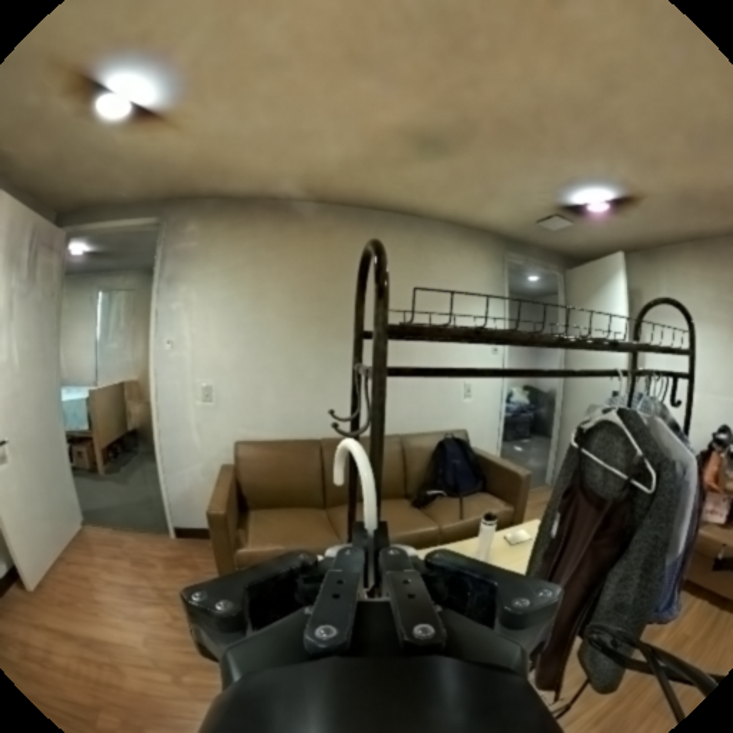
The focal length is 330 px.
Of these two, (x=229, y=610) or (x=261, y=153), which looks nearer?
(x=229, y=610)

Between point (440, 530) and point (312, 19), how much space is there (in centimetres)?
245.0

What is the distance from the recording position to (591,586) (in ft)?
1.715

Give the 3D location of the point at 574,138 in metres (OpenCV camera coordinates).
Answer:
(1.023, -1.122, 1.098)

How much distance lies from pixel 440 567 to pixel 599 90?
1612 millimetres

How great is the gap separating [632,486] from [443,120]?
61.84 inches

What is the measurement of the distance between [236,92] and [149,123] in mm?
499

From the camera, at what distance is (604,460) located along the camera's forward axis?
632 mm

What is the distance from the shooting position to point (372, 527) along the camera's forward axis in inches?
5.96

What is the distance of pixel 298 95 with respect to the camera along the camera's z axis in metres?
1.027

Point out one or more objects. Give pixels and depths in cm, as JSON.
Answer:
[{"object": "white water bottle", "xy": [488, 533], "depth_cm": 133.2}, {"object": "clothes rack", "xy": [378, 382], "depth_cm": 40.8}]

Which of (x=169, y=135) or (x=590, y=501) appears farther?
(x=169, y=135)

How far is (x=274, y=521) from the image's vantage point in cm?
174.4

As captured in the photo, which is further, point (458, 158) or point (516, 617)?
point (458, 158)

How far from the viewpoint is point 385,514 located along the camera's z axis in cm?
189.3

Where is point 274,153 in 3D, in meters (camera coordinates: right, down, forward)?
(-0.511, -1.176, 1.496)

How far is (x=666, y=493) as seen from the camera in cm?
40.6

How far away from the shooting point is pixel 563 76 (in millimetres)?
731
